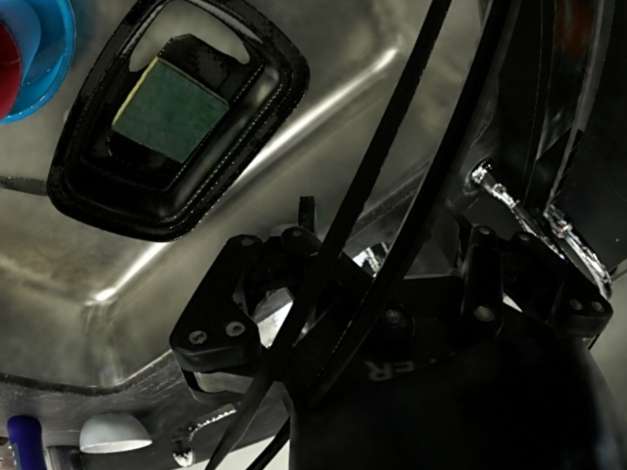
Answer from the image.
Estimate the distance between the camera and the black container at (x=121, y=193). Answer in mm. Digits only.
272
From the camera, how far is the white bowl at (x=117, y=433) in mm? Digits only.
323
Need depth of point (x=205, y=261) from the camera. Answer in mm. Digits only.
329
